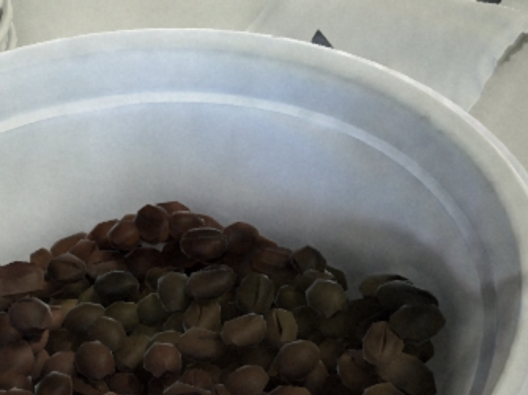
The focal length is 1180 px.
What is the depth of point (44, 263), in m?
0.264
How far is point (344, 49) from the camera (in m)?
0.338
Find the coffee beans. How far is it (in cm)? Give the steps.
Position in the image: (327, 386)
Endpoints: (274, 361), (425, 361)
Apparent size = 425 - 274 = 151 px
Actual size ≈ 2.8 cm
Depth = focal length · actual size / apparent size = 1180 · 2.8 / 151 = 21.9 cm
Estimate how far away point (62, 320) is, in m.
0.251
